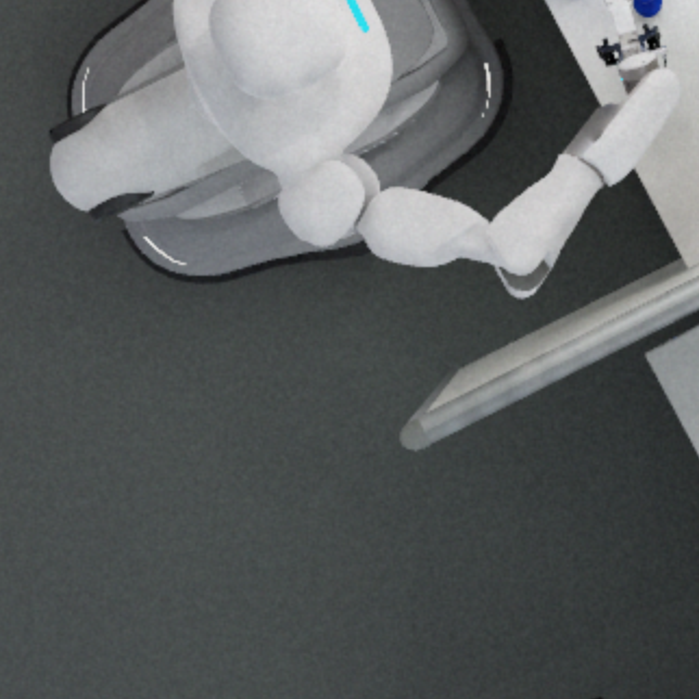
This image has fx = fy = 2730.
Between point [244, 131] and point [159, 215], the object deeper in the scene is point [159, 215].
Between point [413, 137] and point [194, 126], the object deeper in the scene is point [413, 137].
In camera coordinates, point [398, 31] has a depth of 4.85 m.
As the crow flies, point [159, 215] to point [244, 131] is 1.06 m.
The z-distance from the camera to point [665, 274] is 4.63 m.
Point [194, 126] lies at a distance from point [413, 137] of about 0.80 m.
Looking through the camera, point [168, 68] is about 4.99 m away.
